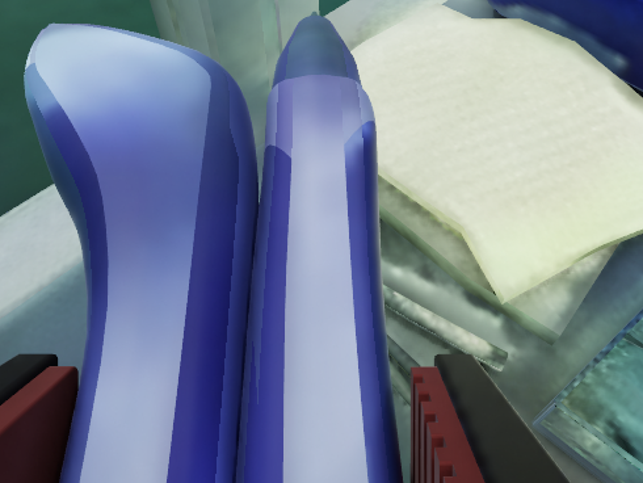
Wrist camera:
Need depth of the thin grey strip at (467,340) from the camera.
[a] 39.5cm
[b] 183.5cm
[c] 85.1cm
[d] 18.3cm
=> d
From this vantage point, how far off is the cream sheet at (436,83)?
[a] 22.2cm
[b] 14.3cm
=> a
Is the gap between the camera and pixel (85,148) smaller than 10cm?
[a] Yes
[b] No
=> a
depth from camera for pixel (118,255)
[a] 3.9cm
[b] 2.2cm
[c] 13.2cm
[d] 7.2cm
=> d
Farther one, pixel (268,244) or pixel (437,37)?
[a] pixel (437,37)
[b] pixel (268,244)
=> a
Depth estimate for pixel (66,106), please.
[a] 8.4cm
[b] 2.2cm
[c] 16.4cm
[d] 4.3cm
=> a
